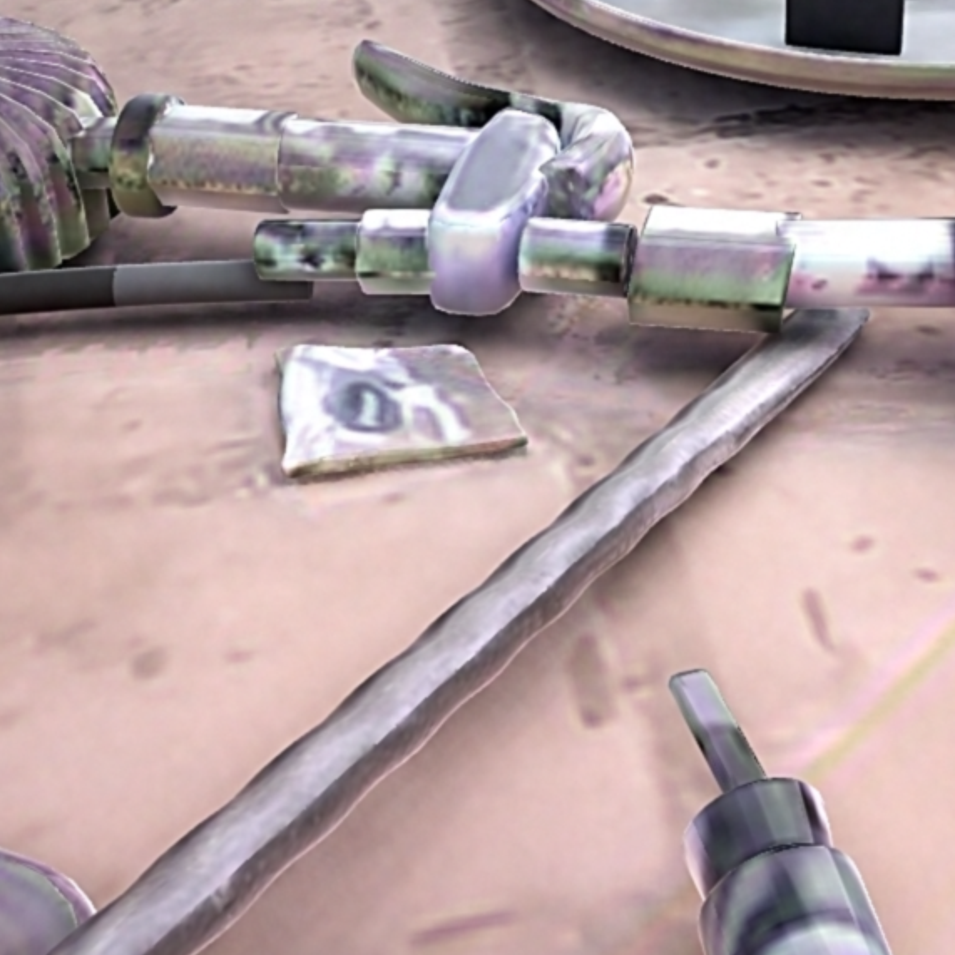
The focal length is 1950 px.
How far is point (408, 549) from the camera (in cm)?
28.9
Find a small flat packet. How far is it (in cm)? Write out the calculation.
Pixel: (331, 405)
Edge pixels: (277, 414), (491, 387)
Size in the image = sqrt((491 - 277)^2 + (414 - 387)^2) = 216 px
Actual size ≈ 3.5 cm
Distance from the camera = focal length * actual size / size in the image = 1950 * 3.5 / 216 = 31.6 cm
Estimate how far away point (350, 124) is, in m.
0.35
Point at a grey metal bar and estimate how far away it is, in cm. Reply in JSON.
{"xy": [149, 930], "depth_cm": 19.5}
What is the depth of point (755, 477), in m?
0.30
